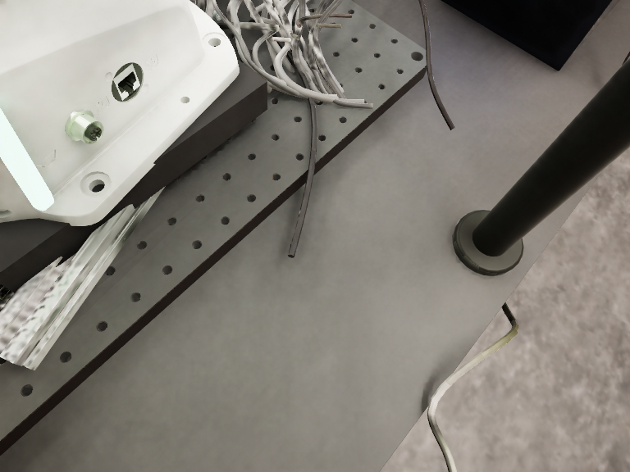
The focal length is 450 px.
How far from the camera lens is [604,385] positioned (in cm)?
116.8

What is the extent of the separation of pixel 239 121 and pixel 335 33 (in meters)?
0.15

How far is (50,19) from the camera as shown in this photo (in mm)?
200

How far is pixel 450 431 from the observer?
3.561 feet

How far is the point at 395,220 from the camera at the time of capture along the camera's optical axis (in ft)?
1.11

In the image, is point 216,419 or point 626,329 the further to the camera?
point 626,329

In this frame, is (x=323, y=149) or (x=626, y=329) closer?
(x=323, y=149)

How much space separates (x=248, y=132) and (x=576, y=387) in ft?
3.90

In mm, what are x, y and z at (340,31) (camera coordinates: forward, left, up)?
(400, -22, 182)

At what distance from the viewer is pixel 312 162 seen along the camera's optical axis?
0.33 metres

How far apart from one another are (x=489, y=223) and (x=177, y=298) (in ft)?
0.70

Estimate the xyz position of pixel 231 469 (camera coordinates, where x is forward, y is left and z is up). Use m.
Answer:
(0.260, 0.048, -0.136)

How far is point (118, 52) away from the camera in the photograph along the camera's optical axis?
0.775 feet

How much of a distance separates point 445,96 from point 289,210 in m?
0.18

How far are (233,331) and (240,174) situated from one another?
0.371 ft

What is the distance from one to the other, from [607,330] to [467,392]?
455 millimetres

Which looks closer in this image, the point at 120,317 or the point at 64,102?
the point at 64,102

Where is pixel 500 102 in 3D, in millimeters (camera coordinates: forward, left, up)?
(400, -166, 119)

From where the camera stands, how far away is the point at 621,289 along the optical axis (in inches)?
51.10

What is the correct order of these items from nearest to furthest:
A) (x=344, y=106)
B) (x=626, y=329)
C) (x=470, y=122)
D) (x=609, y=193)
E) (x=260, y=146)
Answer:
(x=260, y=146)
(x=344, y=106)
(x=470, y=122)
(x=626, y=329)
(x=609, y=193)

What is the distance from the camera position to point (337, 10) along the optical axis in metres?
0.41

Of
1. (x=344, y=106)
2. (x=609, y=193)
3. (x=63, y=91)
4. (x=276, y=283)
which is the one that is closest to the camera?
(x=63, y=91)

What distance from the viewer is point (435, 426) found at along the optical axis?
10.66 inches
